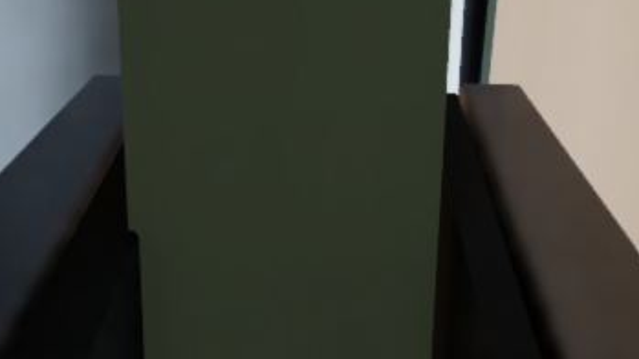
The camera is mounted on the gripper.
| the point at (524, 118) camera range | 7cm |
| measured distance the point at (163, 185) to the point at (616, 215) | 20cm |
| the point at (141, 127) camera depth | 5cm |
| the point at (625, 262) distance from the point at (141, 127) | 2cm |
